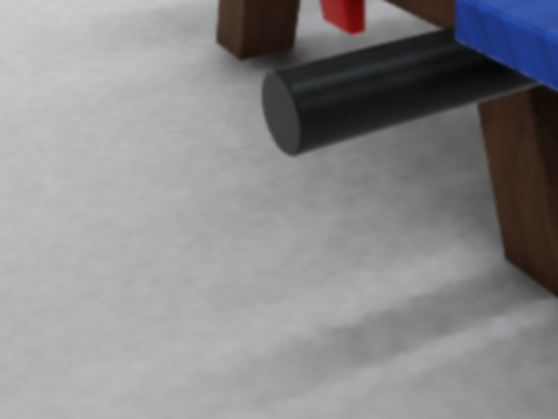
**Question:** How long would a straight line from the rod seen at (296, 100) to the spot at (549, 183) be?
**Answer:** 5.2 cm

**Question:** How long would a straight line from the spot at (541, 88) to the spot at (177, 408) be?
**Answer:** 7.2 cm

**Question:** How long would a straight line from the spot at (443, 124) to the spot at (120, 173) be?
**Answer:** 7.1 cm

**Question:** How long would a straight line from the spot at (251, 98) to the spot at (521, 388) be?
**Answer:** 11.3 cm

